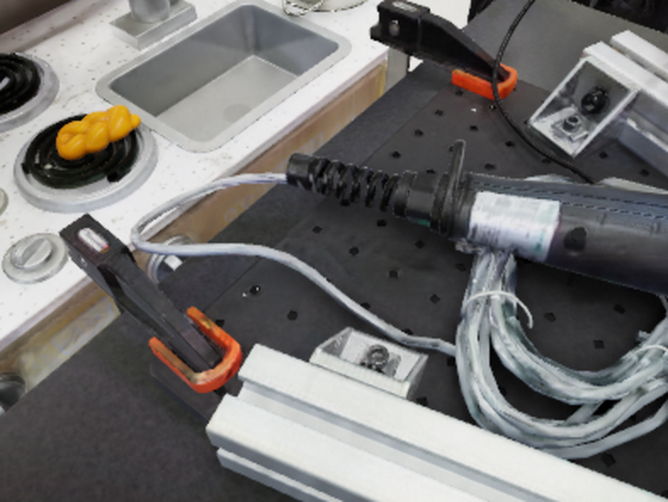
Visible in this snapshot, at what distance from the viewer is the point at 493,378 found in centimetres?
25.5

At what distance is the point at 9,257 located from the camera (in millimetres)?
503

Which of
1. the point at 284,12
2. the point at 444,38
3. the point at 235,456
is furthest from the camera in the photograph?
the point at 284,12

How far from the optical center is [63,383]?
0.282m

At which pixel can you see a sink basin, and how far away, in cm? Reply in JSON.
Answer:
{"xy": [211, 91], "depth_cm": 76.2}

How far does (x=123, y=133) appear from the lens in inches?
22.17

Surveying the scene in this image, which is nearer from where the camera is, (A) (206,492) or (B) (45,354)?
(A) (206,492)

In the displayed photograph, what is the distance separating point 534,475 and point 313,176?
0.178 metres

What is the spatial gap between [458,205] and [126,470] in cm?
19.2

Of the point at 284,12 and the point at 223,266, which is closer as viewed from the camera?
the point at 223,266

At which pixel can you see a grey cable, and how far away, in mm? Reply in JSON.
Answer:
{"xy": [546, 376], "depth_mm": 236}

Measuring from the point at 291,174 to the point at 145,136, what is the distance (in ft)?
1.076

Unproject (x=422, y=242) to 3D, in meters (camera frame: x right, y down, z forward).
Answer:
(0.048, -0.004, 0.319)

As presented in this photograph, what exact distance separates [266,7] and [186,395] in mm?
616

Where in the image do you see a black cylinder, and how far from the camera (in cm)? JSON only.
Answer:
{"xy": [604, 235], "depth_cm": 25.9}

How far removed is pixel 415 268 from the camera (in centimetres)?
30.7

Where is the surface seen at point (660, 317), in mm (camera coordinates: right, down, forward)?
(160, 33, 286)

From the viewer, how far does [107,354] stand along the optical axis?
0.291 meters

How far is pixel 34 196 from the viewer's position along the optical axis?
0.540 metres

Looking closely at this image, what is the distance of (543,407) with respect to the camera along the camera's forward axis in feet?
0.843
